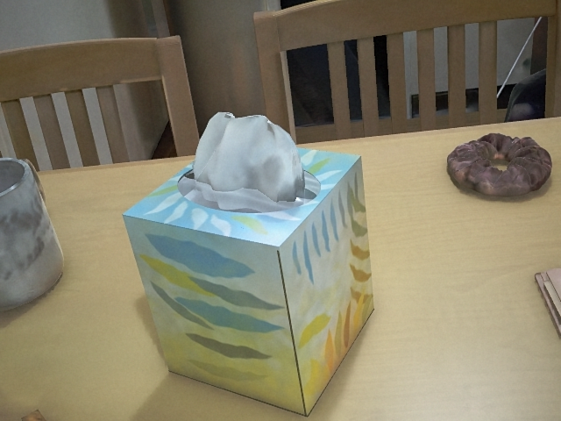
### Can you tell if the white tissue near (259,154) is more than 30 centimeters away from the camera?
Yes.

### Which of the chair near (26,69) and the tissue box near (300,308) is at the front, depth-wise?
That's the tissue box.

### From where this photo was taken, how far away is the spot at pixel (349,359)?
That's 44 centimeters.

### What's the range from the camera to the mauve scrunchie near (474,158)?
Depth: 63 centimeters.

